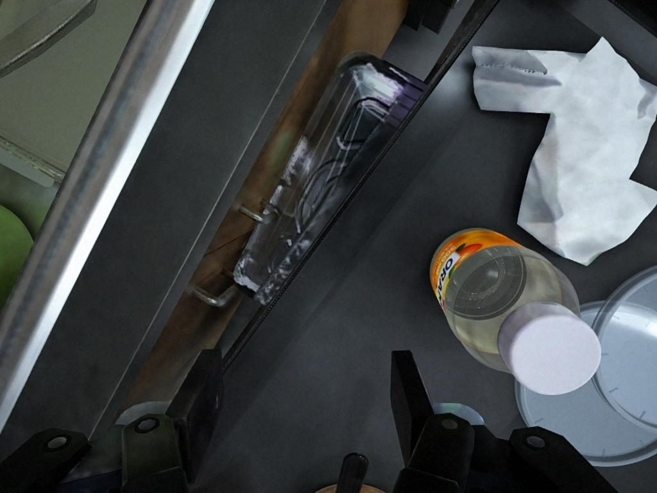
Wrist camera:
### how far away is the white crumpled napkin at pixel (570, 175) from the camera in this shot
27.8 centimetres

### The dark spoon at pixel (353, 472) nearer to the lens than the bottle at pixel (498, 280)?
No

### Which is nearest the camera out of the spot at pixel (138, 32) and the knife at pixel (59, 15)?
The spot at pixel (138, 32)

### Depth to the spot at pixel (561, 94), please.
26.9 centimetres

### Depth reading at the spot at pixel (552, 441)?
10.5 centimetres

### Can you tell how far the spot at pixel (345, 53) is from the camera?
56.0 centimetres

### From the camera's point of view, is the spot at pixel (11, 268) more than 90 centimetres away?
No

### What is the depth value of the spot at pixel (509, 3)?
28.5 centimetres

